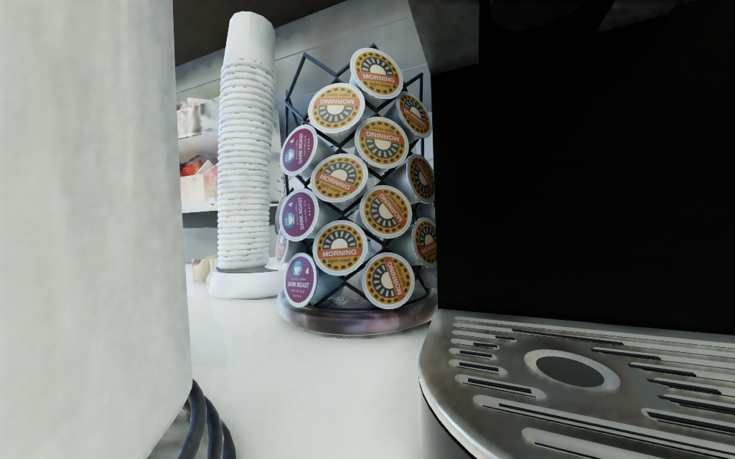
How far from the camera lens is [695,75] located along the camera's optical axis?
0.128 metres

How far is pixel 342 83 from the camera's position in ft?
0.768

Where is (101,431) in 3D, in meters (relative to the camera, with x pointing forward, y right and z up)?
(0.061, -0.063, -0.047)

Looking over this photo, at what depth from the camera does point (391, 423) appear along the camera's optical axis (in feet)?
0.431

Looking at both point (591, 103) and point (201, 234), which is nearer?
point (591, 103)

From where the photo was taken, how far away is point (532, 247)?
15.9cm

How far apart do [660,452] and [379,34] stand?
26.67 inches

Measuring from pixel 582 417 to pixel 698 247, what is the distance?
123 mm

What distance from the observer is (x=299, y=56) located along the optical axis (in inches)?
24.56

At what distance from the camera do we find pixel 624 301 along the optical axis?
14.3 cm

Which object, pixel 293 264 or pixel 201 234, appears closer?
pixel 293 264

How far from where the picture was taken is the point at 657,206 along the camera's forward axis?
13.5 centimetres

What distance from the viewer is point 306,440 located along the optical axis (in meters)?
0.123

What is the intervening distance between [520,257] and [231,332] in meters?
0.260

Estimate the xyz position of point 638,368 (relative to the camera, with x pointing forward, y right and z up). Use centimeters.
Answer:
(10.2, 10.7, -5.5)

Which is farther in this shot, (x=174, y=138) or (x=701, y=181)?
(x=701, y=181)

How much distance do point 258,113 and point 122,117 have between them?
36.0cm
